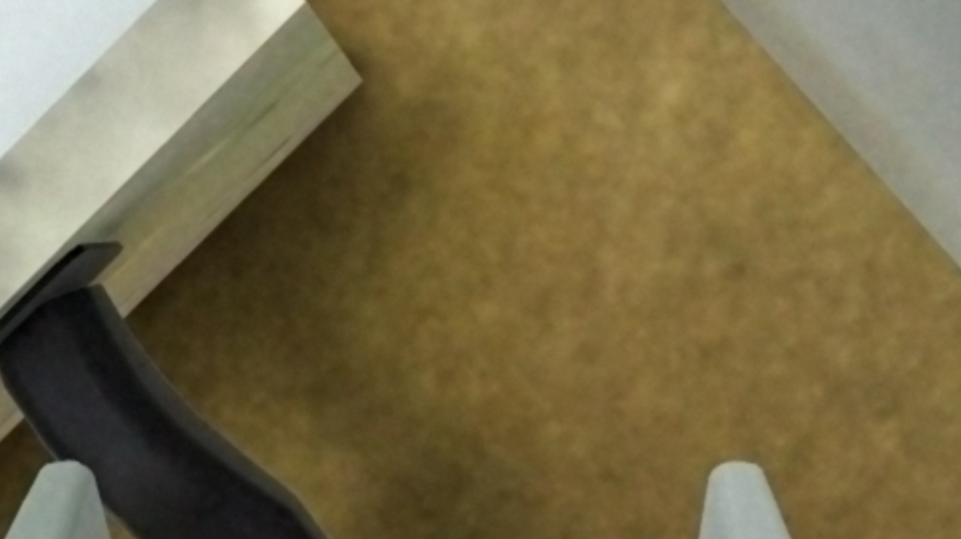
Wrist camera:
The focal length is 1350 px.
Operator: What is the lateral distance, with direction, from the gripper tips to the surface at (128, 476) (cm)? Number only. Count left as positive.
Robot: +5.1
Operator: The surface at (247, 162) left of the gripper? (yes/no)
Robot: Yes.
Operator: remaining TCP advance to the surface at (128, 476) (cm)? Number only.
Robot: 6.1
